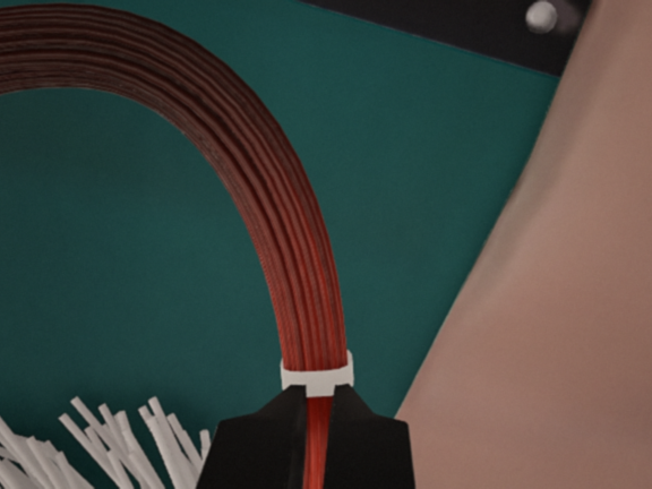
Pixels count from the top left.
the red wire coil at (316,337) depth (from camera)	0.15 m
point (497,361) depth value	0.25 m
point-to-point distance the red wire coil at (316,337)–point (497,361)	0.12 m
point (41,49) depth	0.14 m
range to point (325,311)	0.15 m
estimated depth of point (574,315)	0.25 m
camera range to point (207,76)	0.14 m
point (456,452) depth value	0.26 m
